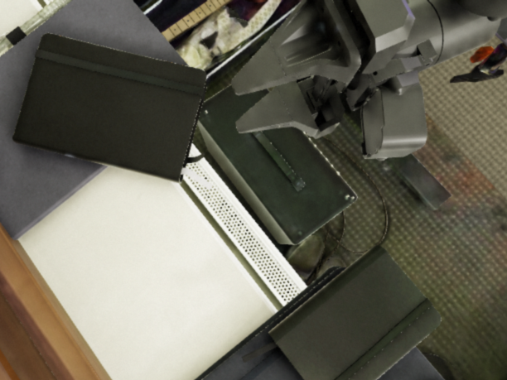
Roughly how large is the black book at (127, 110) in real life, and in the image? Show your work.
Real span: about 14.4 cm
Edge pixels: (27, 86), (196, 127)
Span in pixels = sqrt((196 - 27)^2 + (127 - 86)^2) = 174 px
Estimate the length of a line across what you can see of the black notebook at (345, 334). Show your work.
Real span: about 10.5 cm
Edge pixels: (300, 374), (410, 280)
Span in pixels = sqrt((410 - 300)^2 + (374 - 280)^2) = 145 px
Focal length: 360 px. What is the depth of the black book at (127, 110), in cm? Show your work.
Depth = focal length * real span / span in pixels = 360 * 14.4 / 174 = 29.8 cm
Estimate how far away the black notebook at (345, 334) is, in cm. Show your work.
Depth = focal length * real span / span in pixels = 360 * 10.5 / 145 = 26.1 cm
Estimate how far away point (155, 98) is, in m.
0.29
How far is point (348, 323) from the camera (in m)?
0.26
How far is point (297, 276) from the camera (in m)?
0.48
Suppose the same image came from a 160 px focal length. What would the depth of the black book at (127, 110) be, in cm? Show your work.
Depth = focal length * real span / span in pixels = 160 * 14.4 / 174 = 13.2 cm
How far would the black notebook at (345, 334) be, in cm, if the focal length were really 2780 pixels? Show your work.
Depth = focal length * real span / span in pixels = 2780 * 10.5 / 145 = 201.3 cm
